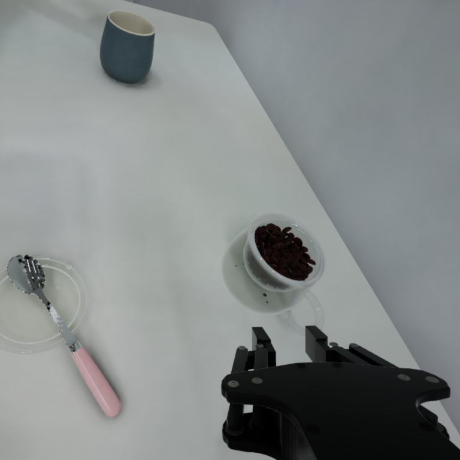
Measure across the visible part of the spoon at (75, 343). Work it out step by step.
Physical size ≈ 16.1 cm
Edge pixels: (14, 256), (120, 407)
Size in pixels = √((120 - 14)² + (407 - 256)²) = 184 px
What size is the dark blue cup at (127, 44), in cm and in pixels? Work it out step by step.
Physical size ≈ 11.7 cm
Edge pixels: (121, 82), (133, 12)
Size in pixels = √((133 - 121)² + (82 - 12)²) = 71 px
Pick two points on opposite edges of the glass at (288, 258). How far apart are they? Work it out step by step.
Physical size ≈ 11.3 cm
Edge pixels: (261, 314), (304, 225)
Size in pixels = √((304 - 261)² + (314 - 225)²) = 99 px
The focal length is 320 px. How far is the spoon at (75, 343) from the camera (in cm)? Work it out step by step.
Depth = focal length × physical size / size in pixels = 320 × 16.1 / 184 = 28.0 cm
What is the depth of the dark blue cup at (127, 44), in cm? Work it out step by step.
Depth = focal length × physical size / size in pixels = 320 × 11.7 / 71 = 52.7 cm
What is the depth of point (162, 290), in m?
0.352
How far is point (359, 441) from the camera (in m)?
0.095
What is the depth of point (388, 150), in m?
0.456
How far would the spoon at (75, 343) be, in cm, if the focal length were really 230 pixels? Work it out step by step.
Depth = focal length × physical size / size in pixels = 230 × 16.1 / 184 = 20.1 cm
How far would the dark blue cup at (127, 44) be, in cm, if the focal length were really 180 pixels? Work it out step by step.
Depth = focal length × physical size / size in pixels = 180 × 11.7 / 71 = 29.7 cm
